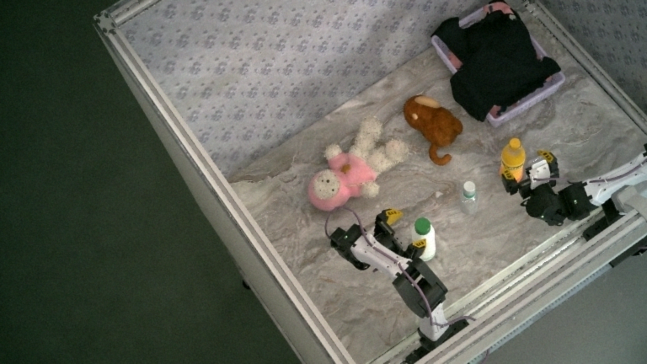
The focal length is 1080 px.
**Question:** How much farther into the scene does the point at (20, 232) lie than the clear plastic bottle located at (469, 205)? Round it. Write numbers in words.
**Answer:** Four feet.

**Question:** How much farther into the scene does the pink garment located at (489, 9) lie than the point at (474, 344)? Round it. Write numbers in words.
**Answer:** Four feet.

**Question:** How much farther into the scene does the point at (331, 200) lie than the point at (643, 198)? Round it. Write numbers in words.
**Answer:** Three feet.

**Question:** How far away does the point at (270, 215) sit from the point where this was shot? Round it. Write numbers in words.
**Answer:** Ten feet.

**Question:** Camera distance of the orange brown plush toy located at (436, 118)? Round it. Write numbers in words.
**Answer:** Ten feet.

**Question:** Could you work out the distance between the clear plastic bottle located at (469, 205) and the orange brown plush toy located at (436, 118)? Round it. Write numbers in words.
**Answer:** One foot.

